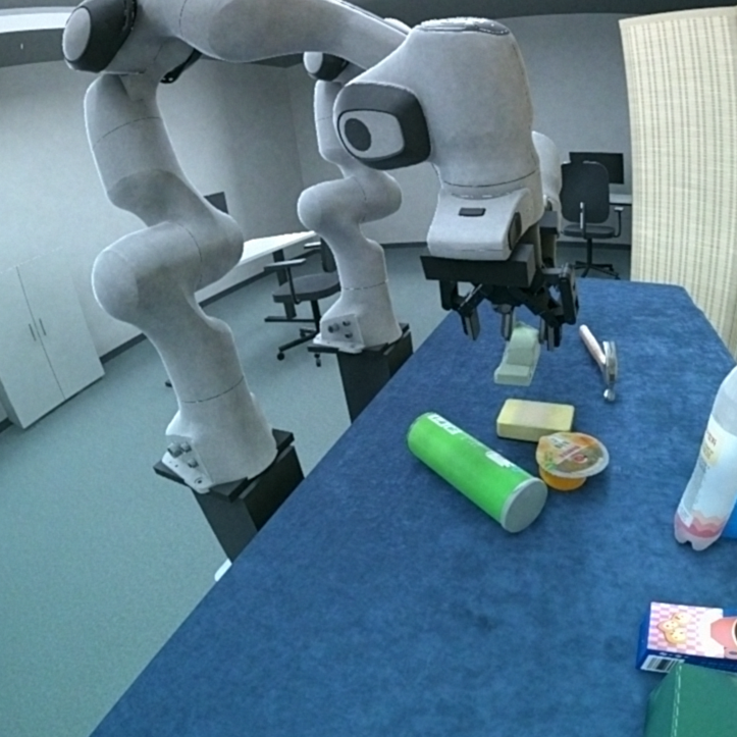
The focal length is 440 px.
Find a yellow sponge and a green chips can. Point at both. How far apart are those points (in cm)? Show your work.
Yellow sponge: at (515, 412), depth ≈ 67.1 cm
Green chips can: at (463, 457), depth ≈ 53.7 cm
Offset in the image plane ≈ 10.9 cm
Depth offset = 67.1 - 53.7 = 13.4 cm
Distance = sqrt(offset in the image plane^2 + depth offset^2) = sqrt(10.9^2 + 13.4^2) = 17.3 cm
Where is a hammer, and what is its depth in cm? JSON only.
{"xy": [611, 365], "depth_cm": 69.2}
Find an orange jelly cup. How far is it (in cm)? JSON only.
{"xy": [571, 467], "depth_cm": 52.9}
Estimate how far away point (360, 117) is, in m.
0.31
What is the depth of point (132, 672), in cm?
98.8
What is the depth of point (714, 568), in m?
0.39
